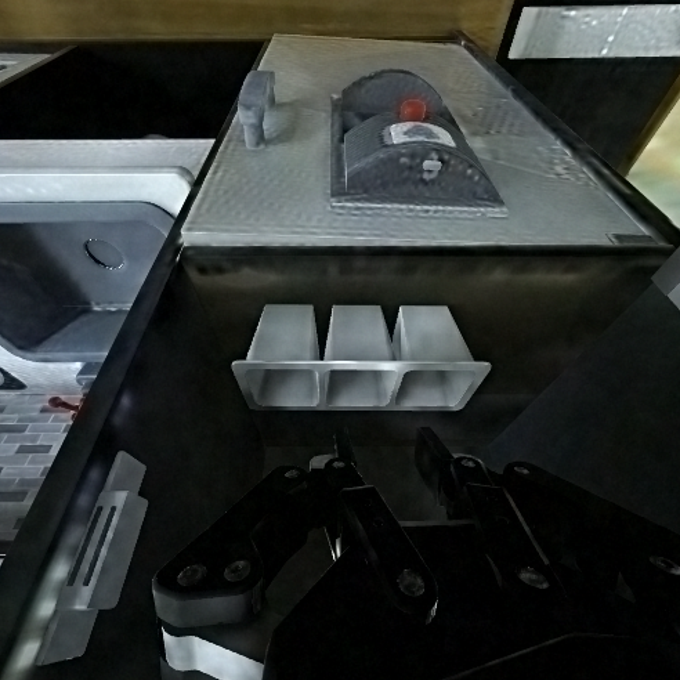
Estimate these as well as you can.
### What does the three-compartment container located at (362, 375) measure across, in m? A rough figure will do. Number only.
0.07

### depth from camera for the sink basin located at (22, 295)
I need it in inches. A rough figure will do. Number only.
14

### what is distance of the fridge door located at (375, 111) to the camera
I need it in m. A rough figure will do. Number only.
0.29

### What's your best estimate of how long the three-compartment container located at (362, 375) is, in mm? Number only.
122

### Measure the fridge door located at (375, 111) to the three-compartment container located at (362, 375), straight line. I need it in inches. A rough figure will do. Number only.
10

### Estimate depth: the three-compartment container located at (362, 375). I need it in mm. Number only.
211

